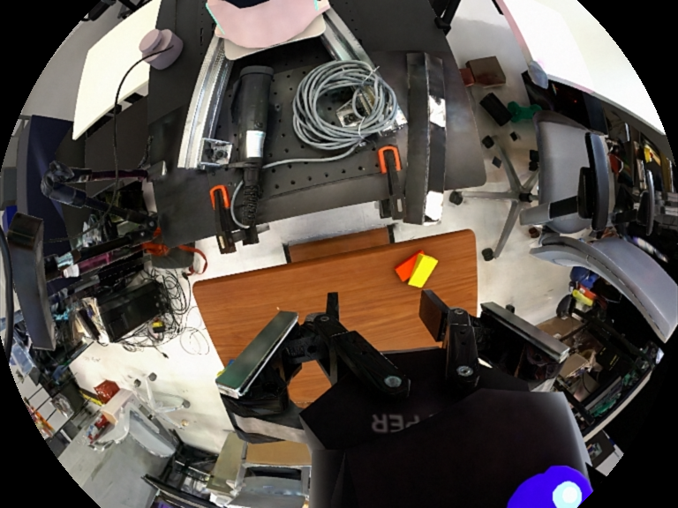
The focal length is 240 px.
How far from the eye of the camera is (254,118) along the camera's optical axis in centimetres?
28.5

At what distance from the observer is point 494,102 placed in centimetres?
91.0

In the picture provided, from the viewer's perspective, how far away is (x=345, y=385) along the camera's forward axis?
75mm

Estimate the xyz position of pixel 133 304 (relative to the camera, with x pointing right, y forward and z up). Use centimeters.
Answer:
(-113.0, 96.2, -27.9)

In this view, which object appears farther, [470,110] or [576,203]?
[576,203]

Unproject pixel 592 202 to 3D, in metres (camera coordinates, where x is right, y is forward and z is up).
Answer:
(0.622, 0.341, 0.127)

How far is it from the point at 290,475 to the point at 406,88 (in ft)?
5.997

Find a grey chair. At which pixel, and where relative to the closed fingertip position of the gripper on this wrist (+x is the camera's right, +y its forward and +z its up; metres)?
(579, 191), offset (0.579, 0.205, 0.191)

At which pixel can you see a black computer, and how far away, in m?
[115, 317], 0.809 m

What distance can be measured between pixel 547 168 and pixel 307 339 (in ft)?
2.976

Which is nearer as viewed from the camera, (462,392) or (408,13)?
(462,392)

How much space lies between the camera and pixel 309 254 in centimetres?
113.9

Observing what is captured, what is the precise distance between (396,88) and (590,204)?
1.804 feet

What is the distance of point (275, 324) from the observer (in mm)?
103

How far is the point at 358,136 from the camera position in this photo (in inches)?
11.11

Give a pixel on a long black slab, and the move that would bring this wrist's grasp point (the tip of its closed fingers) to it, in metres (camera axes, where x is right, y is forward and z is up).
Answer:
[432,153], offset (0.112, 0.155, 0.187)

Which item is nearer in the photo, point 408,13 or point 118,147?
point 408,13

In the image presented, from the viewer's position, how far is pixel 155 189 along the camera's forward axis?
13.86 inches

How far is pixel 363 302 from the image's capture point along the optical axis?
0.445 meters

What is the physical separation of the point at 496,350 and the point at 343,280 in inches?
13.31

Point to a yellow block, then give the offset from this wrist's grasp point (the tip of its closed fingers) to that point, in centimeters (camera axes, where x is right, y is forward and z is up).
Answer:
[418,277], offset (11.1, 23.8, -0.7)
